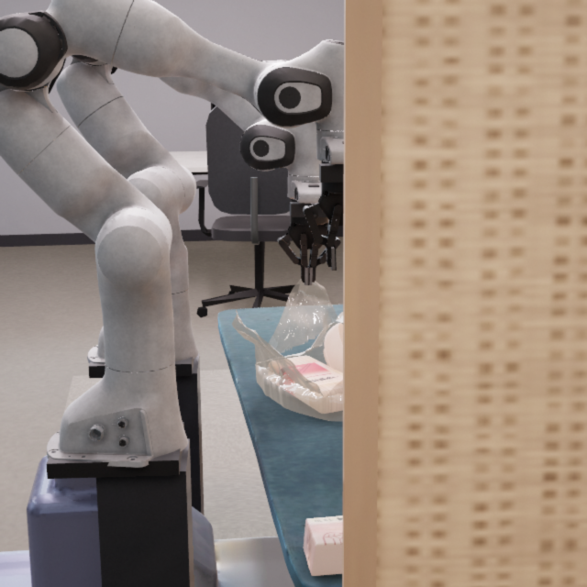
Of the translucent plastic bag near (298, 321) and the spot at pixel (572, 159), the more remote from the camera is the translucent plastic bag near (298, 321).
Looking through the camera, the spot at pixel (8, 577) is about 2.30 m away.
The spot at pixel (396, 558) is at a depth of 1.03 m.
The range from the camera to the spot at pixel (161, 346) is 1.72 m.
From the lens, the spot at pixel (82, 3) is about 1.59 m away.
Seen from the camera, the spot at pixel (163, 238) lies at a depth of 1.64 m.
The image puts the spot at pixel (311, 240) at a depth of 2.19 m.
